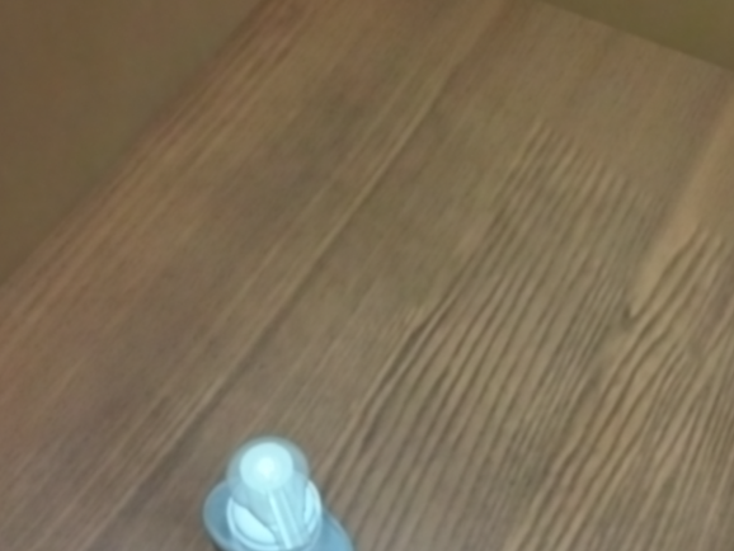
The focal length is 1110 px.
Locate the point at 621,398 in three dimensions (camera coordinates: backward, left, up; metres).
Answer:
(-0.701, -0.164, -0.079)

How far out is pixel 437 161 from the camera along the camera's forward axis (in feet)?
2.692

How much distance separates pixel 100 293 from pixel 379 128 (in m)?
0.233

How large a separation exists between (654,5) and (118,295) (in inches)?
18.28

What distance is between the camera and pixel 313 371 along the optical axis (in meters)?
0.716

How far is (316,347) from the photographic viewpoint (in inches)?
28.61

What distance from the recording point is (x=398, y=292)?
75.2 centimetres

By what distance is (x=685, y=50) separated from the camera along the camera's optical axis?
2.912 ft

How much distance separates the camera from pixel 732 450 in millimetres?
677

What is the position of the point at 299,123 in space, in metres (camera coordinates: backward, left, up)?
(-0.842, 0.048, 0.112)

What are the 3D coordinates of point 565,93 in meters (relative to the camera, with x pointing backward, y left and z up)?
(-0.863, -0.155, 0.143)

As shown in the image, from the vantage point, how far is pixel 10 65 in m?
0.689

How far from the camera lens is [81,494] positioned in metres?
0.669

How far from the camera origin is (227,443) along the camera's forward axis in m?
0.687
